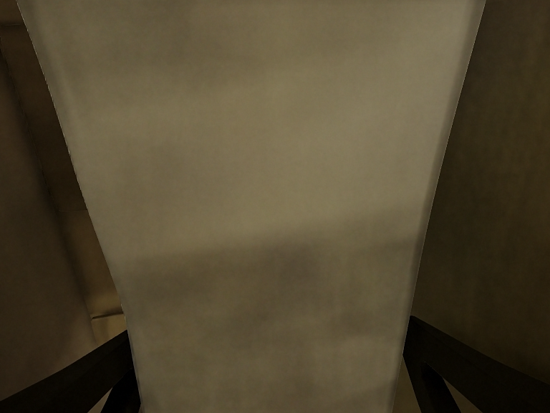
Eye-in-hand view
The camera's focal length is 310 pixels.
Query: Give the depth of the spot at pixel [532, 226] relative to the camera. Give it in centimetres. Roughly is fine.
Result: 8 centimetres.
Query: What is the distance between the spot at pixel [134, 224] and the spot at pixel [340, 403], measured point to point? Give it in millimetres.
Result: 85 millimetres.
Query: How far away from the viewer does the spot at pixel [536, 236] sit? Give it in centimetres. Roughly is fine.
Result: 8 centimetres.
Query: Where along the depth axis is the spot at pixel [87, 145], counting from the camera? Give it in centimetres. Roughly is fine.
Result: 6 centimetres.
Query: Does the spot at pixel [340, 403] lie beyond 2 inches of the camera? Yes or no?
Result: Yes.
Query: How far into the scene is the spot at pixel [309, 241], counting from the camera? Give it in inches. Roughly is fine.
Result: 3 inches.
